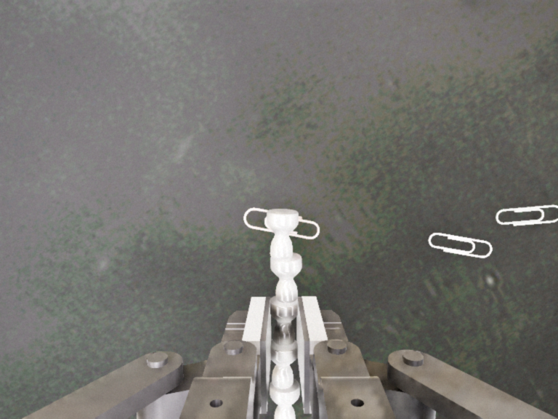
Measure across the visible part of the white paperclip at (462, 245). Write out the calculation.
Real size ~ 2.8 cm
Opposite edges: (428, 240), (491, 250)
Size in the image = sqrt((491 - 428)**2 + (250 - 240)**2) = 64 px
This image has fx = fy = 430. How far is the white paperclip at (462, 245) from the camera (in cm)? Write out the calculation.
Depth = focal length * real size / size in the image = 430 * 2.8 / 64 = 18.8 cm
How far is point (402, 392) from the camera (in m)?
0.102
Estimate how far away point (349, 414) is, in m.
0.078
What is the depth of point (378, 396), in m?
0.084
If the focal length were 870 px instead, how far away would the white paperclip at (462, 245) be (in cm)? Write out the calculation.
Depth = focal length * real size / size in the image = 870 * 2.8 / 64 = 38.1 cm
